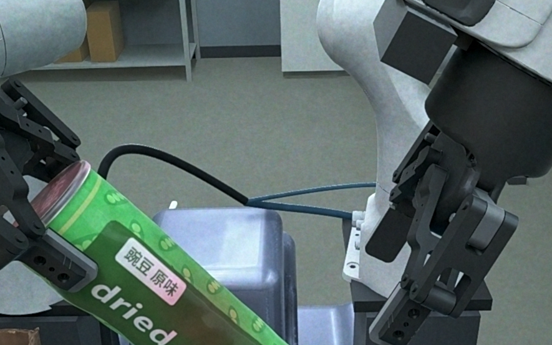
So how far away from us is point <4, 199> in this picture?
Roughly 33.3 cm from the viewpoint.

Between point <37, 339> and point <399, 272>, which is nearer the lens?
It's point <37, 339>.

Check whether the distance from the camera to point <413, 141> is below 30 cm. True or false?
False.

